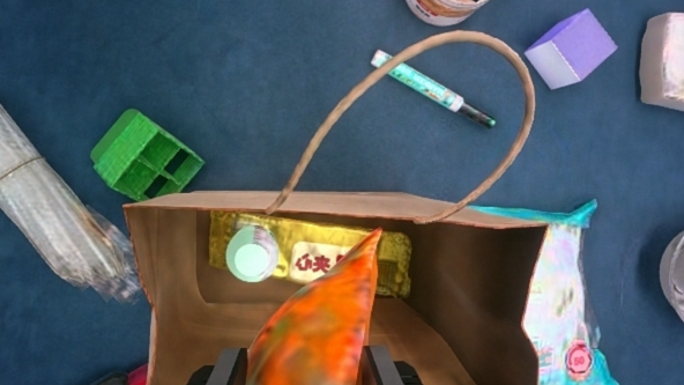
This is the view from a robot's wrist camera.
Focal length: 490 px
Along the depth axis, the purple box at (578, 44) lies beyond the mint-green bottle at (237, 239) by 12.9 cm.
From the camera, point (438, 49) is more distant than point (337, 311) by 35.1 cm.
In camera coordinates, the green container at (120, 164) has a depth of 41.1 cm.
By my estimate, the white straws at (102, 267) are 43.1 cm from the camera.
